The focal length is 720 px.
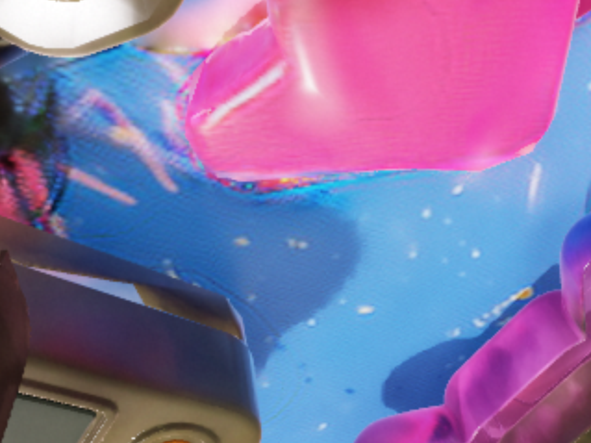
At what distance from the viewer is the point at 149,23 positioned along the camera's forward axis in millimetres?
114

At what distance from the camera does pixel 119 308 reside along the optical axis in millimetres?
165

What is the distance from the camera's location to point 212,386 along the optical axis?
162mm

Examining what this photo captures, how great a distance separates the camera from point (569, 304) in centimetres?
19.1

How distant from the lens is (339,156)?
0.151 metres

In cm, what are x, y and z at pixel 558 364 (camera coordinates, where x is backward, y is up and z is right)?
(-23.6, -4.8, 8.9)

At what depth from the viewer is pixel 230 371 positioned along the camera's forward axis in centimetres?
16.9

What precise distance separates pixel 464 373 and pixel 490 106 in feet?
0.345

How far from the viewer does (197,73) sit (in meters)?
0.157

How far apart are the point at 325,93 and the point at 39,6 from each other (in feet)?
0.167

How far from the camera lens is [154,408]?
155 mm

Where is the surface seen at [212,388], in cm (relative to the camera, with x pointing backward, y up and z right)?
(-16.2, -3.7, -1.8)

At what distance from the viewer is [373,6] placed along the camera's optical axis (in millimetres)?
123

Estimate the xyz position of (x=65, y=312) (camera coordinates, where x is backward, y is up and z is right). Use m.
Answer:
(-0.155, -0.019, -0.047)

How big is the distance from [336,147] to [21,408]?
81mm
